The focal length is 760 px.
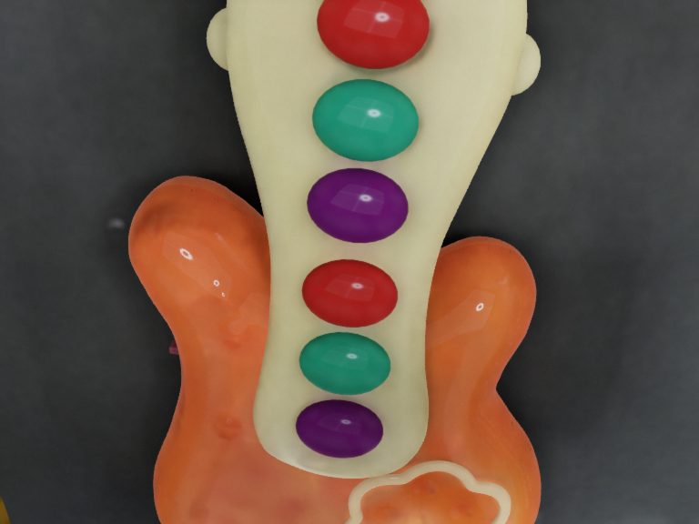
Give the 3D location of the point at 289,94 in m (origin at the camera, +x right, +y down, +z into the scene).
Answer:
(-0.010, -0.028, 0.125)

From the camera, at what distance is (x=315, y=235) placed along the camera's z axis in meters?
0.136

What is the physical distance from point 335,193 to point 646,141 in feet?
0.220

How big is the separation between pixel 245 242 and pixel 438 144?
0.140 ft

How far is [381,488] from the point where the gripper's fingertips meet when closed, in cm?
7.6

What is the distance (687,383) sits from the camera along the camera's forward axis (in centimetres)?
17.8

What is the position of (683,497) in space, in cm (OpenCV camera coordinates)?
(8.6, 6.0, 19.4)

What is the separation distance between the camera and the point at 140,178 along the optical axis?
163mm

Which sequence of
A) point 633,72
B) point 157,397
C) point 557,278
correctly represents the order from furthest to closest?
point 157,397 → point 557,278 → point 633,72

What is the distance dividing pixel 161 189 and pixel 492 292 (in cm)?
6.7

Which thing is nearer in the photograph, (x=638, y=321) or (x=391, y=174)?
(x=391, y=174)

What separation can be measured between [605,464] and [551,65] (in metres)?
0.103

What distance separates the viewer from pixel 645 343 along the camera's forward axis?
174mm

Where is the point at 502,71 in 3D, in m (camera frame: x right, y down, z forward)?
(0.025, -0.031, 0.122)

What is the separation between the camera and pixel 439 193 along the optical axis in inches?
5.18

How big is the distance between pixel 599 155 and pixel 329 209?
0.060m

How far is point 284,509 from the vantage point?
17.1cm

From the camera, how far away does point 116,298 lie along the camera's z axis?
17.7 centimetres

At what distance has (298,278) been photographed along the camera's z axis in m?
0.140

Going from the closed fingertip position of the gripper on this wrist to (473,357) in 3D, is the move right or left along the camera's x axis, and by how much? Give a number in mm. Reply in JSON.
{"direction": "right", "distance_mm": 19}

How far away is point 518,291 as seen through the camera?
0.487 feet

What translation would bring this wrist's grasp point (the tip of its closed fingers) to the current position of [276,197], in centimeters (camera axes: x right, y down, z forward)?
(-1.8, -4.2, 4.0)

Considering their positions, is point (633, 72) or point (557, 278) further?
point (557, 278)

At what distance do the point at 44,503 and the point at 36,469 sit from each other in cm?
1.2

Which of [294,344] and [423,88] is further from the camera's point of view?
[294,344]

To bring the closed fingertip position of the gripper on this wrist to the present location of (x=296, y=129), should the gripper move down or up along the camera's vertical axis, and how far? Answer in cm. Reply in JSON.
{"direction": "up", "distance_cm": 5.3}

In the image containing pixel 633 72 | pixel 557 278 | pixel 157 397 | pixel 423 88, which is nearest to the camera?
pixel 423 88
